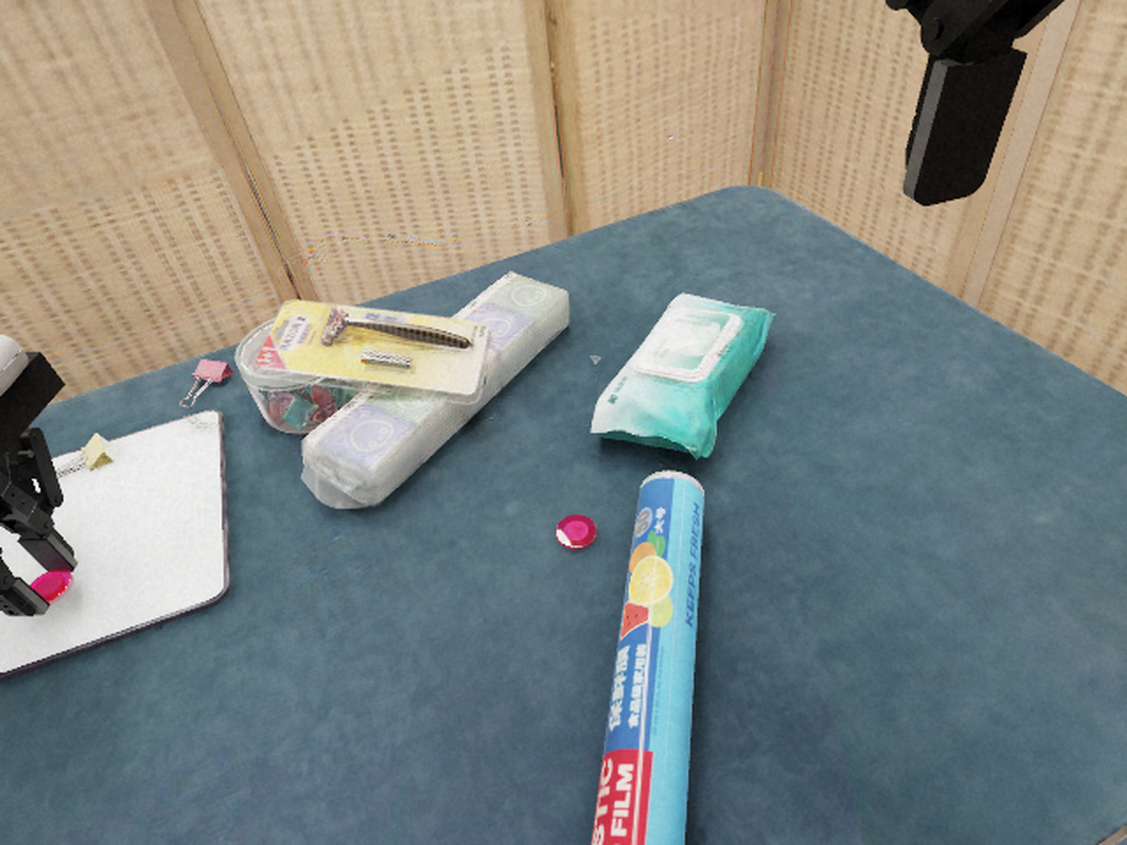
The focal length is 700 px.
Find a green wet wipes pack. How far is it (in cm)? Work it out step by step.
Location: (668, 365)
Edge pixels: (637, 350), (732, 397)
Size in the image = √((732 − 637)² + (397 − 350)²) = 106 px
Physical size ≈ 8.9 cm
Depth = focal length × physical size / size in the image = 700 × 8.9 / 106 = 58.8 cm
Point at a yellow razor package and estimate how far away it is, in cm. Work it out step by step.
Location: (439, 351)
Edge pixels: (266, 336), (483, 364)
Size in the image = √((483 − 266)² + (364 − 336)²) = 219 px
Physical size ≈ 18.5 cm
Depth = focal length × physical size / size in the image = 700 × 18.5 / 219 = 59.1 cm
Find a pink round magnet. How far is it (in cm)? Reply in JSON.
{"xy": [46, 588], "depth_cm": 49.4}
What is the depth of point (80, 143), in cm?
98.7
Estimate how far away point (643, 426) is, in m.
0.540
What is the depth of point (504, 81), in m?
1.001
